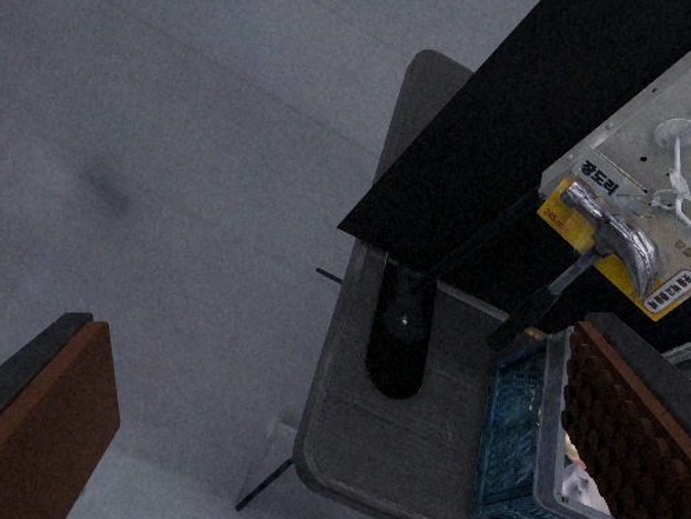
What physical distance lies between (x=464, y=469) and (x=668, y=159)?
0.425 m

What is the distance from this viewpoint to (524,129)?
0.601 metres

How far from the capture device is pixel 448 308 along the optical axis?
843mm

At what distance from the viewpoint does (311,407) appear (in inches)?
28.06

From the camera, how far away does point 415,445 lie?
29.03 inches

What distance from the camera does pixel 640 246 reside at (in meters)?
0.496

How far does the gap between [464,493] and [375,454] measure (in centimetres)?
11.8

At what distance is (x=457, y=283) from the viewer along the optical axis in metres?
0.854

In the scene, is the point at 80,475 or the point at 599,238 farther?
the point at 599,238

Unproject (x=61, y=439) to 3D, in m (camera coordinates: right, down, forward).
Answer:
(-0.039, 0.024, 0.086)

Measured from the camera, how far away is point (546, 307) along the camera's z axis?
603 mm

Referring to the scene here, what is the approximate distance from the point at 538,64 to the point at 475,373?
0.423 meters

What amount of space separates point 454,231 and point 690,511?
0.706 meters

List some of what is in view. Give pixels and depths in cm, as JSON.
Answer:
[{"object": "hammer", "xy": [624, 246], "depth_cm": 50.0}]

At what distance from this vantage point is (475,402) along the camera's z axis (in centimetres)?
79.5

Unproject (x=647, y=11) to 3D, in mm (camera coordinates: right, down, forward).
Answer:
(236, -193, 471)
